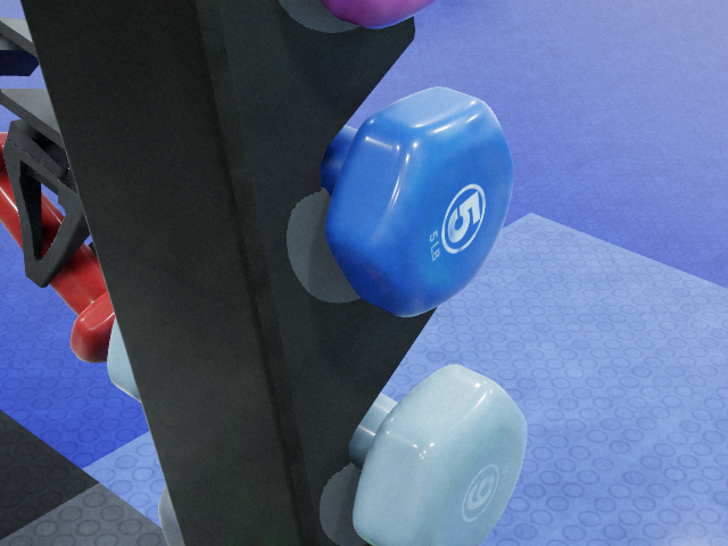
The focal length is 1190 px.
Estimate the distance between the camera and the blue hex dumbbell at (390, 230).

36.7 cm.

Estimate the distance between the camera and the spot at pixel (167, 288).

42.5 cm.

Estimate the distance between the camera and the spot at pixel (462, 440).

43.9 cm.

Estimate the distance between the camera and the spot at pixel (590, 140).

237.0 cm.

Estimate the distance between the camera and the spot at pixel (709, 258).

195.6 cm.

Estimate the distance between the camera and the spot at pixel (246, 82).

34.5 cm.

